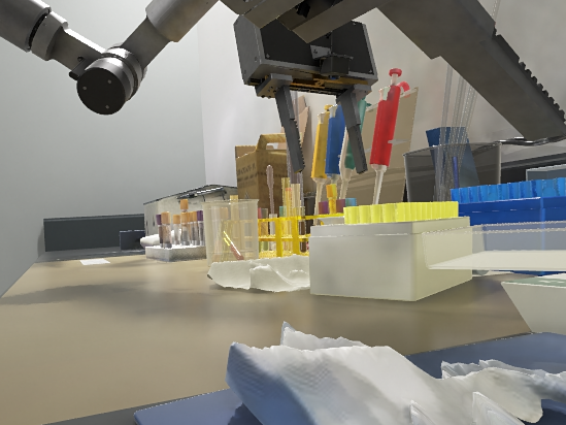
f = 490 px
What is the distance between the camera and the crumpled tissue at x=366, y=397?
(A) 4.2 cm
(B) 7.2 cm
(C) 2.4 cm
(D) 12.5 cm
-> D
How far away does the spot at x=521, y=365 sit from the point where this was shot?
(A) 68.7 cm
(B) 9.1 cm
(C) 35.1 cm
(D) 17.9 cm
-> D
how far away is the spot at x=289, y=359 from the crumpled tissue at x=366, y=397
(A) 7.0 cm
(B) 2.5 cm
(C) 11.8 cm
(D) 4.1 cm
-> B
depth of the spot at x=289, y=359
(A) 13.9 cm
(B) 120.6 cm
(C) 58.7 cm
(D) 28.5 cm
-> A
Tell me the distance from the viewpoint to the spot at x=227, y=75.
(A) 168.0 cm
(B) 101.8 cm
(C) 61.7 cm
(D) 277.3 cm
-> A
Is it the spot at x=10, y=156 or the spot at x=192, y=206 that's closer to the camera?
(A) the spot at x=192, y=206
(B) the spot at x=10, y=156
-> A
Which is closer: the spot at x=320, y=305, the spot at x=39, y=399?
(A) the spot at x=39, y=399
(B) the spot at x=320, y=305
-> A
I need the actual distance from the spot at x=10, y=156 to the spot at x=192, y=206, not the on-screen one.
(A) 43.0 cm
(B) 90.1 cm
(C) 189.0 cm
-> B
